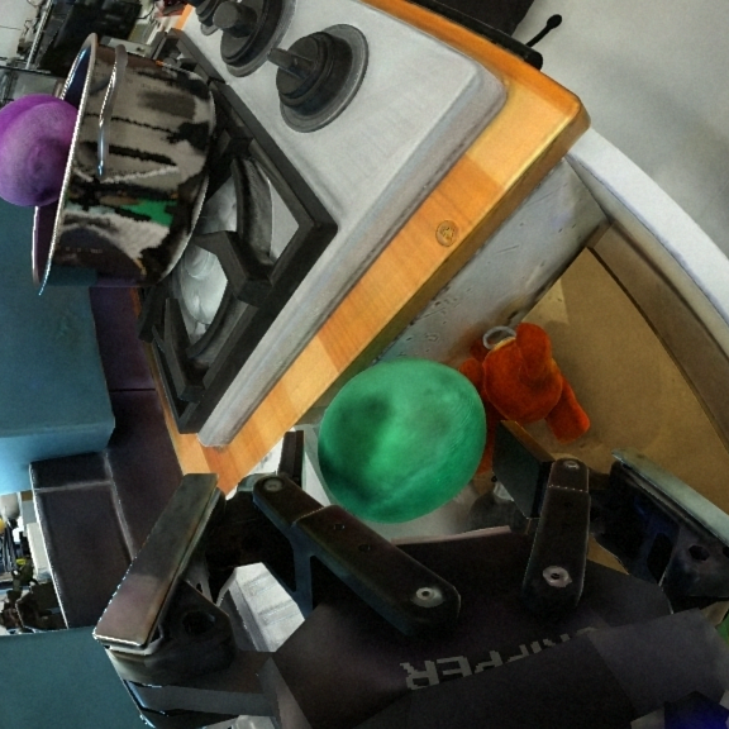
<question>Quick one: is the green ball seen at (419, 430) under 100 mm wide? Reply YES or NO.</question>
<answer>YES.</answer>
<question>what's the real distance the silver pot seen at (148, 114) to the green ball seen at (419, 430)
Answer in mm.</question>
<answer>154</answer>
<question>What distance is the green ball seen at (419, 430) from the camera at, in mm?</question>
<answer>134</answer>
